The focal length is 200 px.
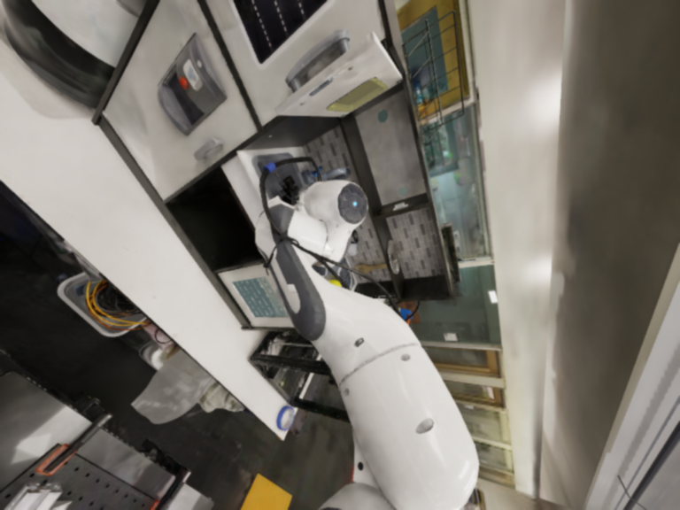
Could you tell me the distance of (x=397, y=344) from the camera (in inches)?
8.20

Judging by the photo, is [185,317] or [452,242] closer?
[185,317]

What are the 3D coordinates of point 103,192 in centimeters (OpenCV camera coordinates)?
(-74.9, -19.7, 62.8)

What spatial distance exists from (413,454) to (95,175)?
1.026 meters

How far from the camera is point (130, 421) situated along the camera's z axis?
1172 millimetres

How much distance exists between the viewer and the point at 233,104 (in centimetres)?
43.3

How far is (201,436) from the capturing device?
4.753 feet

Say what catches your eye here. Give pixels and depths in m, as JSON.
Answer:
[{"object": "fridge door", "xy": [190, 106], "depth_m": 0.481}, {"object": "microwave oven door", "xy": [321, 92], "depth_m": 0.282}, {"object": "coiled cables", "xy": [109, 299], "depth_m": 0.798}, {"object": "grey sheet", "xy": [185, 386], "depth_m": 0.807}]

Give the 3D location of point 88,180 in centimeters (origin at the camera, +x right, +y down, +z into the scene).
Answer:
(-76.8, -22.8, 60.5)

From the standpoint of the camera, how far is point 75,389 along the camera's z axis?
3.383 feet

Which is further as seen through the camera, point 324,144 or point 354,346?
point 324,144

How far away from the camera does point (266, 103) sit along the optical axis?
1.327 ft

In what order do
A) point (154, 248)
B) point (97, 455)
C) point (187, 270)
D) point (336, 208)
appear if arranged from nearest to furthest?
1. point (336, 208)
2. point (97, 455)
3. point (154, 248)
4. point (187, 270)

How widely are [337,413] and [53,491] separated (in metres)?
0.852

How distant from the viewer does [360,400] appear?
188 mm

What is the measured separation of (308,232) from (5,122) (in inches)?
33.85

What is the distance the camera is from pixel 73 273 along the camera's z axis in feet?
2.732

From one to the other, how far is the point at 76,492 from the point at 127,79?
3.009 ft
